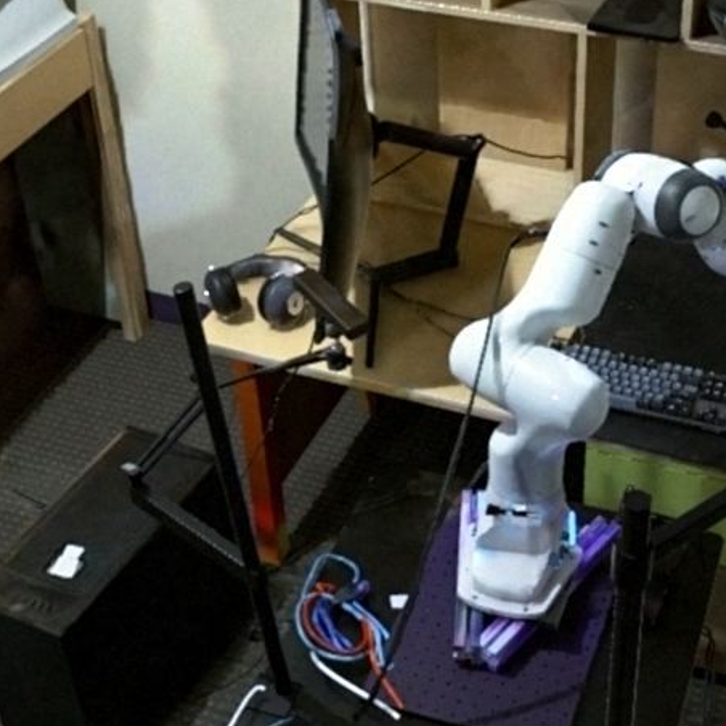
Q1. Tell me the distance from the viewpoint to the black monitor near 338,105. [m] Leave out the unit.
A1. 2.38

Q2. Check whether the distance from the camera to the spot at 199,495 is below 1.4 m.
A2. no

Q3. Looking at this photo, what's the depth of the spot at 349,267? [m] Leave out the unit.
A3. 2.54

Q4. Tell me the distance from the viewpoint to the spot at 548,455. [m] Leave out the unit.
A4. 2.07

